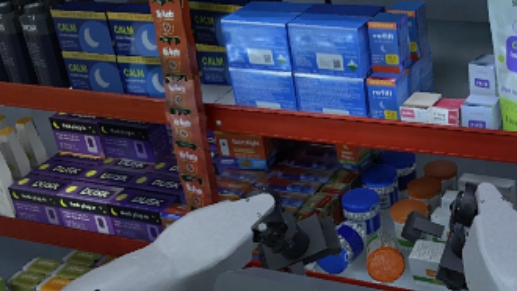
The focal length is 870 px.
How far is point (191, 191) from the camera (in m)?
1.524
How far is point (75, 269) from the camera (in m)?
2.106
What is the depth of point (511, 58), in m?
1.238
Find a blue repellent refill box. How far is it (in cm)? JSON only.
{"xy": [387, 102], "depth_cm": 132.1}
